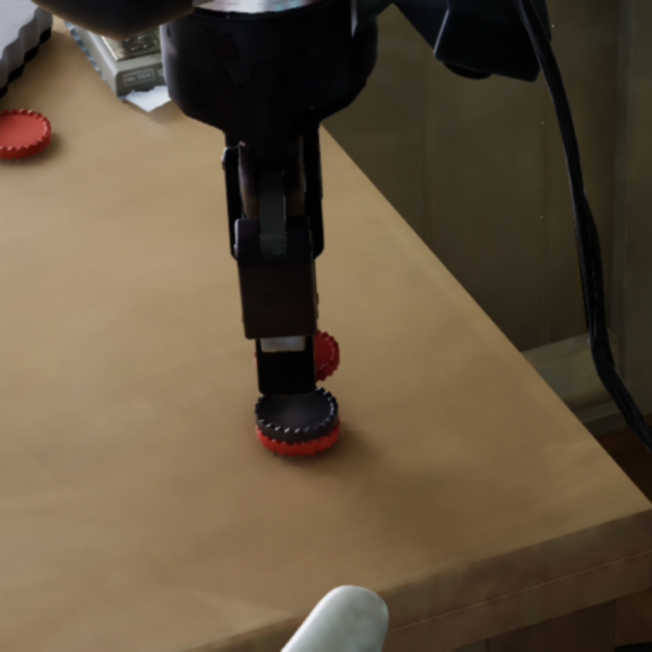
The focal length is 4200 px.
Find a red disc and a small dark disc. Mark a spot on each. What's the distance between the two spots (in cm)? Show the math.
Red disc: pixel (23, 133), depth: about 181.0 cm
Small dark disc: pixel (308, 421), depth: about 161.8 cm
Difference in the image plane: about 16.4 cm
Depth difference = 181.0 - 161.8 = 19.2 cm
Total distance = sqrt(difference in the image plane^2 + depth difference^2) = sqrt(16.4^2 + 19.2^2) = 25.3 cm
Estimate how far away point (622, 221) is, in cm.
276.7
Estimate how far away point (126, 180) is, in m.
1.78
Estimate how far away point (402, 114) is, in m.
2.67
